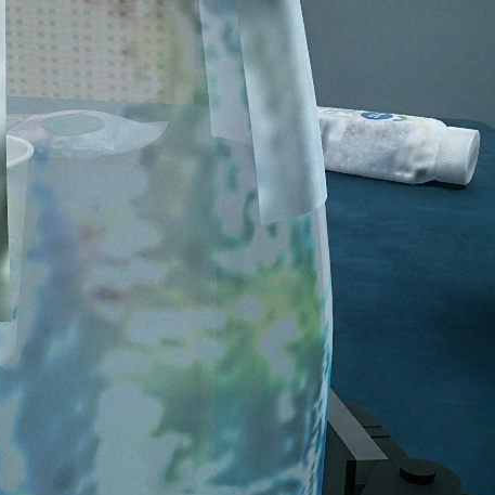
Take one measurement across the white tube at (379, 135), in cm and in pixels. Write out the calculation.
Real size ≈ 5.3 cm
Endpoints: (374, 177), (382, 112)
Size in the image = √((382 − 374)² + (177 − 112)²) = 65 px
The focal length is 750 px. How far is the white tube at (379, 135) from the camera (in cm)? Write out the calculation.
Distance = focal length × real size / size in the image = 750 × 5.3 / 65 = 61.2 cm
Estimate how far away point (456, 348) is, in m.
0.319
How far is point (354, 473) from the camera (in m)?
0.115
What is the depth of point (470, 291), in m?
0.376
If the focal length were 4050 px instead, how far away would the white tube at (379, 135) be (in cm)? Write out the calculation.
Distance = focal length × real size / size in the image = 4050 × 5.3 / 65 = 330.2 cm
